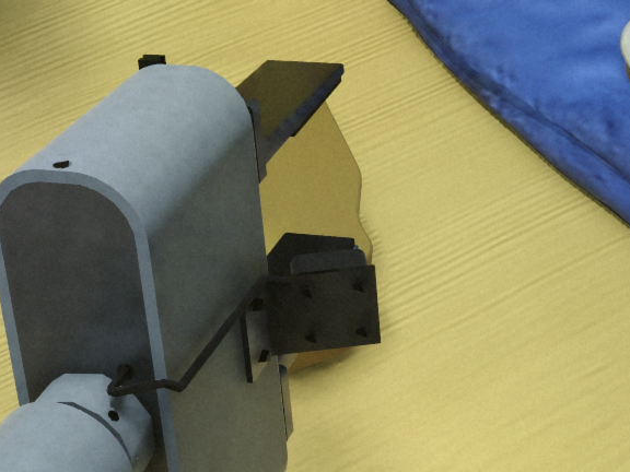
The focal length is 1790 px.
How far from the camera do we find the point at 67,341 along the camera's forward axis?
0.495 metres

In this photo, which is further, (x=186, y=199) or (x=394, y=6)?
(x=394, y=6)

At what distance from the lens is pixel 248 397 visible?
553mm

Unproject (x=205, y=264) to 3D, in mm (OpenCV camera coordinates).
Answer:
(-31, 8, 510)

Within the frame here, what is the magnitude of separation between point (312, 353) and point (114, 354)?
1.074 feet

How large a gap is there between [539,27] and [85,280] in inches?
20.27

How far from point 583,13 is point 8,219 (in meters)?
0.536

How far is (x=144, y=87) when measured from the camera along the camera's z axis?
1.713ft

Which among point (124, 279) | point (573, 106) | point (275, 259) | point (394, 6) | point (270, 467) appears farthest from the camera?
point (394, 6)

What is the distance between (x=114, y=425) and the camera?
0.484 metres

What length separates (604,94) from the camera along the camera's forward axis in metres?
0.907

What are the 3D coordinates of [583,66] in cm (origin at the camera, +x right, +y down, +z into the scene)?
(13.9, -8.8, 92.6)

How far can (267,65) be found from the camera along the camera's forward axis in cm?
64.2

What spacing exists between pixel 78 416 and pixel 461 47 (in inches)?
20.26

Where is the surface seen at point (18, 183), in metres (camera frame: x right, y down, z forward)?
(-0.079, -0.014, 0.476)

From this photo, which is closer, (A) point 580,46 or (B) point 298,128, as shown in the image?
(B) point 298,128

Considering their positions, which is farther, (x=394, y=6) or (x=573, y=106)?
(x=394, y=6)

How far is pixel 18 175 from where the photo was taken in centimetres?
47.5

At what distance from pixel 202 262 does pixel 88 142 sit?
5.0 cm

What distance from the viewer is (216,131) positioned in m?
0.517

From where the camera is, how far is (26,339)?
1.640ft

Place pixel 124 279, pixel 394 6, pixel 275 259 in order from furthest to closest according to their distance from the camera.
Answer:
pixel 394 6, pixel 275 259, pixel 124 279
